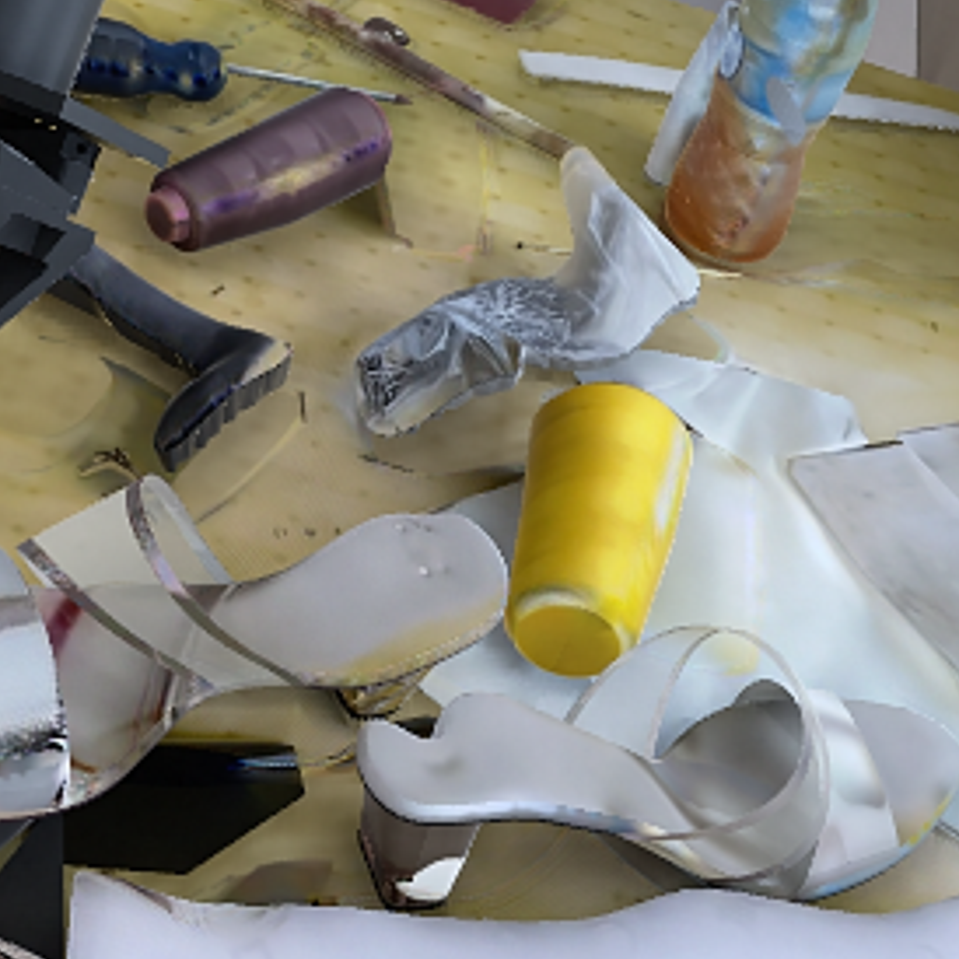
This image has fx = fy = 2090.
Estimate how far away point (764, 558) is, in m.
0.916
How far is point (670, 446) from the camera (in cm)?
85.8
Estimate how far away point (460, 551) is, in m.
0.775
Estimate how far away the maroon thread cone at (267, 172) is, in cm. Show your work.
True size ≈ 4.7 cm
Edges: (246, 129), (293, 223)
Size in the image = sqrt((293 - 246)^2 + (223 - 129)^2) = 105 px
Distance from the camera = focal length * true size / size in the image = 2090 * 4.7 / 105 = 93.6 cm
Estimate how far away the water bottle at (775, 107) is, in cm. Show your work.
True size ≈ 5.6 cm
Edges: (714, 83), (821, 126)
Size in the image = sqrt((821 - 714)^2 + (126 - 83)^2) = 115 px
Distance from the camera = focal length * true size / size in the image = 2090 * 5.6 / 115 = 101.8 cm
